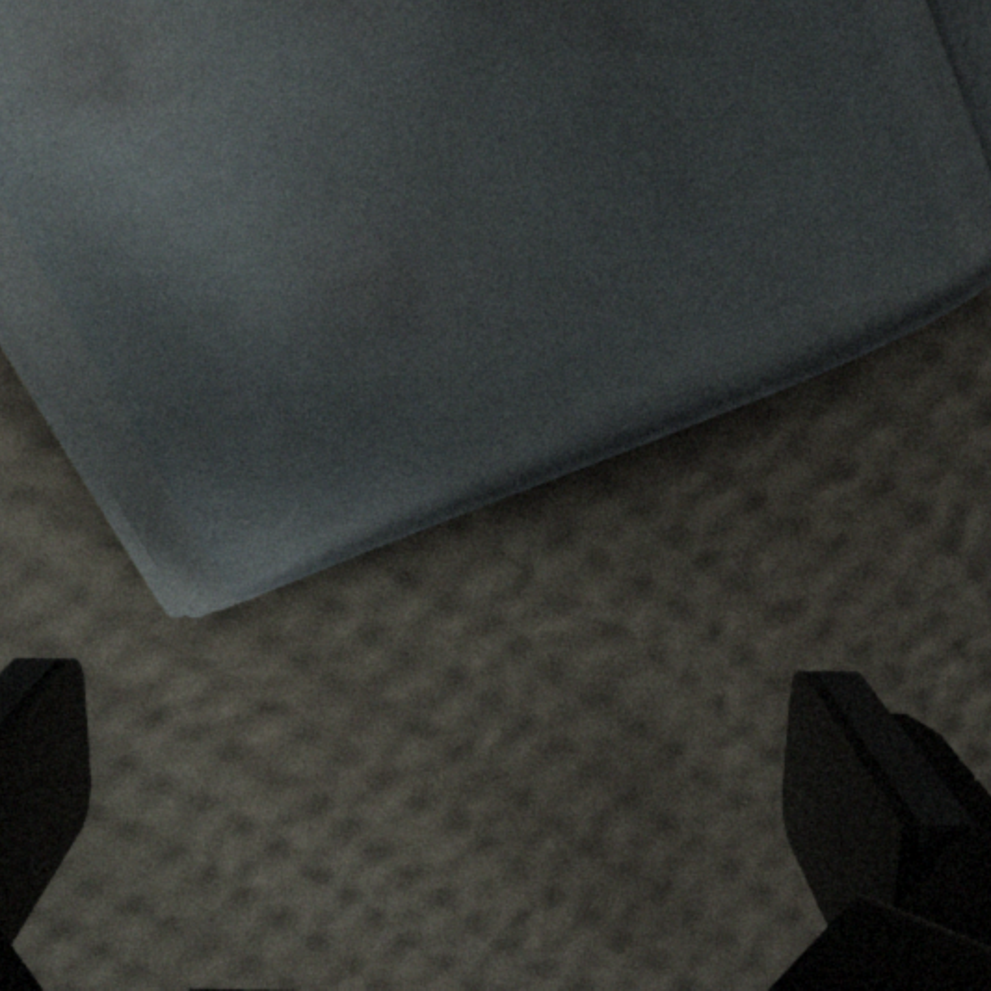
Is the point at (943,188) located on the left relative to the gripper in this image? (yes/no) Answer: No
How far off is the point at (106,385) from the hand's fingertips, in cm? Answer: 7.2 cm
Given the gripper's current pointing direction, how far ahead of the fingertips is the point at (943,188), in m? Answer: 0.028 m
